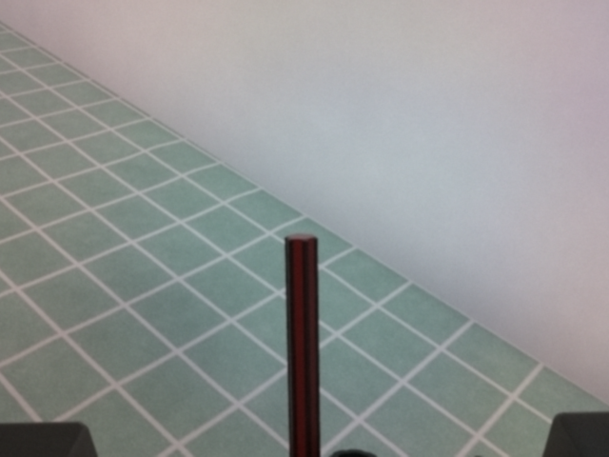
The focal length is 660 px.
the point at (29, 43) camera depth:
66.7 centimetres
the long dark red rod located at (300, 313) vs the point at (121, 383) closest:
the long dark red rod located at (300, 313)
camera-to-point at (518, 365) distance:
38.2 centimetres
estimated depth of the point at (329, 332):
38.1 centimetres
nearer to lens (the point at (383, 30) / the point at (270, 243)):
the point at (383, 30)
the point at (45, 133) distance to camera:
52.1 centimetres
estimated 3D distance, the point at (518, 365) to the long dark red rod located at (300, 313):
26.8 centimetres
